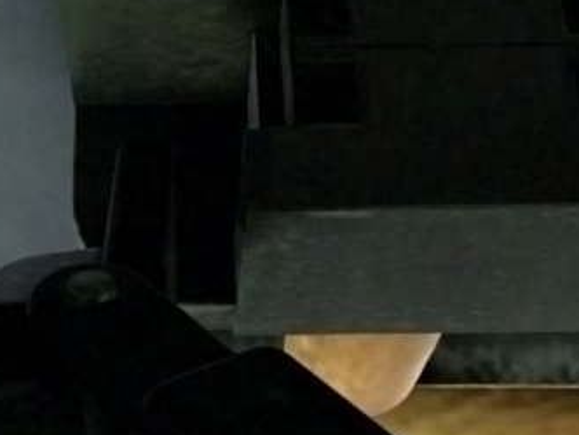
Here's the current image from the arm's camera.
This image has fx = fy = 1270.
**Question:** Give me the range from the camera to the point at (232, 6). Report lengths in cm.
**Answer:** 16.5 cm.

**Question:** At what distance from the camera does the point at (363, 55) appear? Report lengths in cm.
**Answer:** 15.4 cm.

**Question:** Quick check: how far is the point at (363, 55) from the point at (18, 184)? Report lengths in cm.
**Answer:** 10.1 cm.

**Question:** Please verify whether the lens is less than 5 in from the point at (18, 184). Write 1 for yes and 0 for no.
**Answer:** 0

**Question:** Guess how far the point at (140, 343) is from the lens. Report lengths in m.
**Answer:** 0.108 m.

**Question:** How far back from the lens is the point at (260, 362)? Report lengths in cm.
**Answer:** 9.8 cm.

